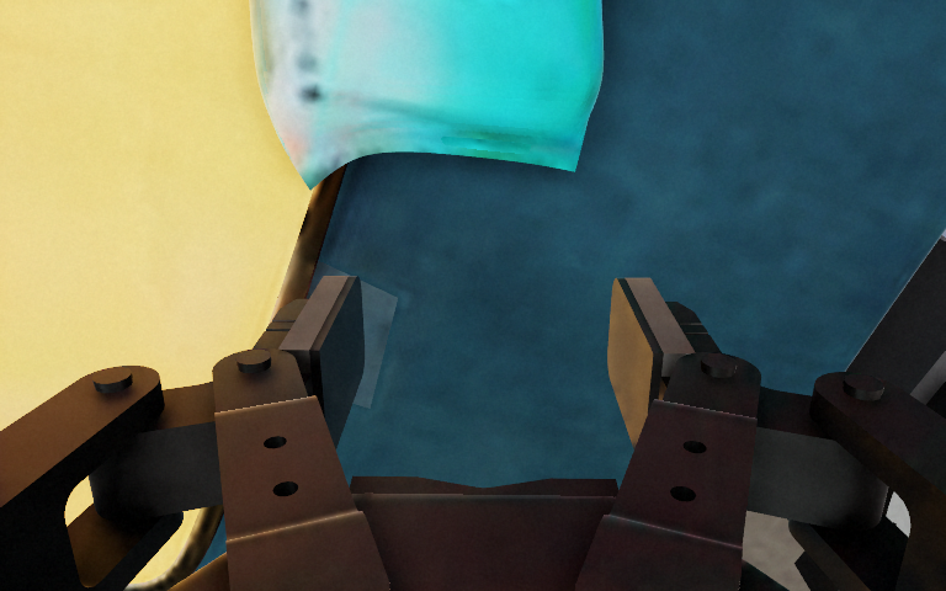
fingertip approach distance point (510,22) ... 3.0 in
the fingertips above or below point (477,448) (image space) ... above
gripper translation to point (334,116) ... left: 1.8 in, then up: 1.1 in, then forward: 3.3 in
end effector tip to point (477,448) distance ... 6.7 in
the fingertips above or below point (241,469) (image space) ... above
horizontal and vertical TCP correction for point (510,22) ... right: 0.2 in, then up: 2.2 in
